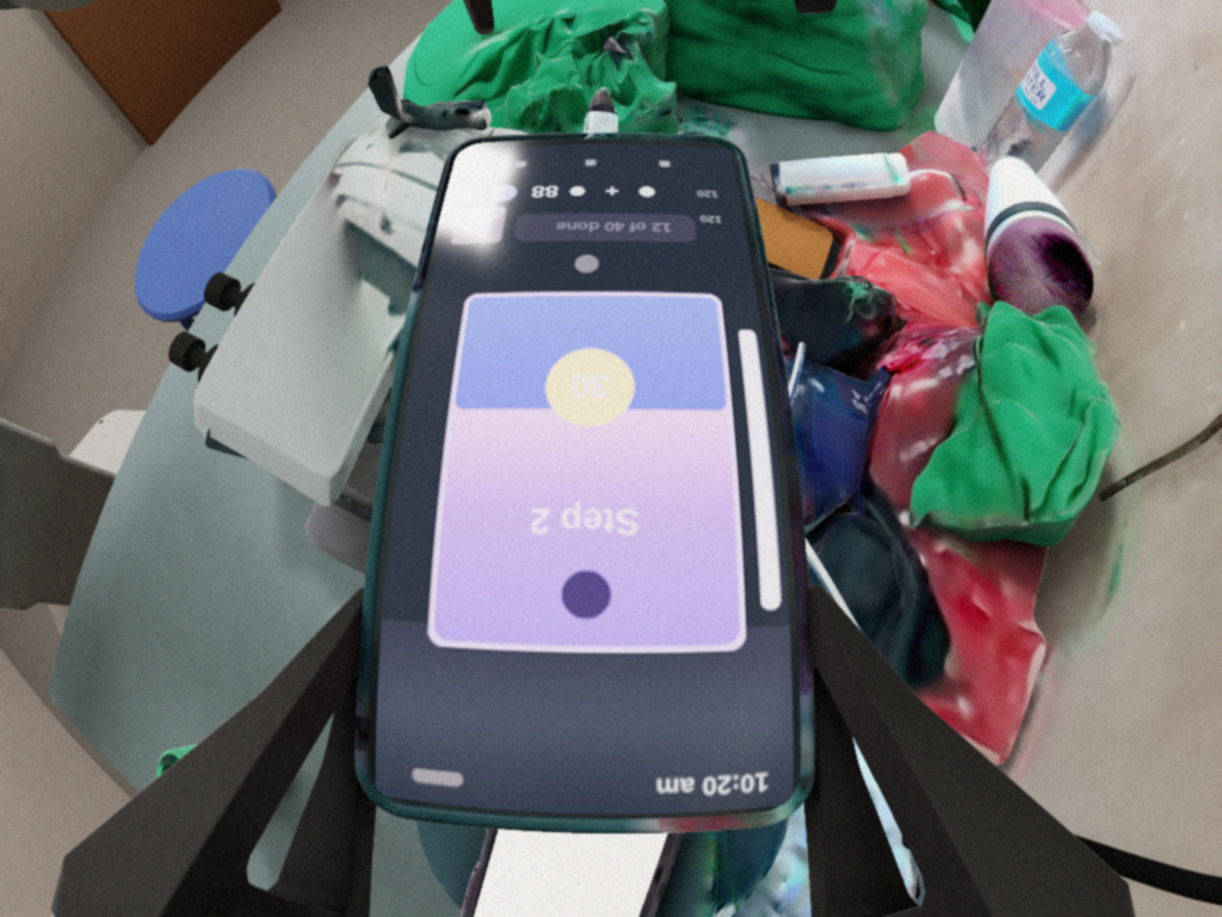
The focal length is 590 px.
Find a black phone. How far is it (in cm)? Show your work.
Pixel: (621, 388)
Endpoints: (377, 482), (799, 482)
Size in the image = 799 - 377 = 422 px
Real size ~ 8.0 cm
Depth = focal length * real size / size in the image = 590 * 8.0 / 422 = 11.2 cm
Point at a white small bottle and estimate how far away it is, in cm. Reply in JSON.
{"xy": [866, 167], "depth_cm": 38.7}
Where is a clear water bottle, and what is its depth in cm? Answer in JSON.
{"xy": [1075, 57], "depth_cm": 26.6}
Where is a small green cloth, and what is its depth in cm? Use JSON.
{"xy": [1031, 487], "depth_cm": 21.4}
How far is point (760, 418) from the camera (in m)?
0.111
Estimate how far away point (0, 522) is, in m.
0.346
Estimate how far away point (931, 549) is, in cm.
25.3
